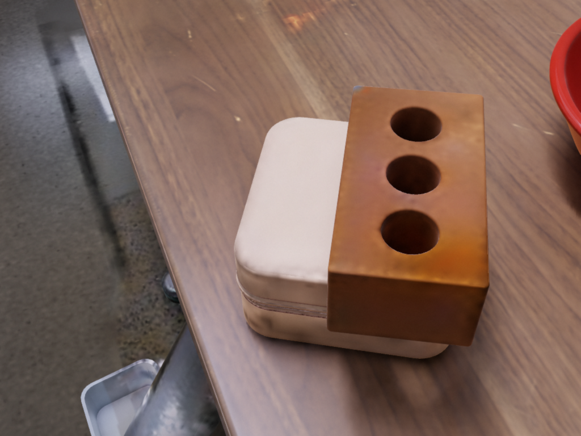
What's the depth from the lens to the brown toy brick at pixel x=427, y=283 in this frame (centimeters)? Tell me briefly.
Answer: I'd estimate 25.5 cm.
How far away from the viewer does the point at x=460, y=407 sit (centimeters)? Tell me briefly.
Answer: Somewhere near 32.1 cm.
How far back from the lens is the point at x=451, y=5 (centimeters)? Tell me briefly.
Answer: Approximately 51.5 cm.
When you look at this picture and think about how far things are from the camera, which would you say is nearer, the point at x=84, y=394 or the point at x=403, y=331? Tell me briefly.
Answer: The point at x=403, y=331 is the nearer one.
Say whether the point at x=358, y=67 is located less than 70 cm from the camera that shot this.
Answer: yep
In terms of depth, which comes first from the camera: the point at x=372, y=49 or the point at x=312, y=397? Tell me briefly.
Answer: The point at x=312, y=397 is nearer the lens.
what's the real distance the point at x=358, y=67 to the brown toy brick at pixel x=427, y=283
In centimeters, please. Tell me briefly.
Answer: 24.8 cm or so.
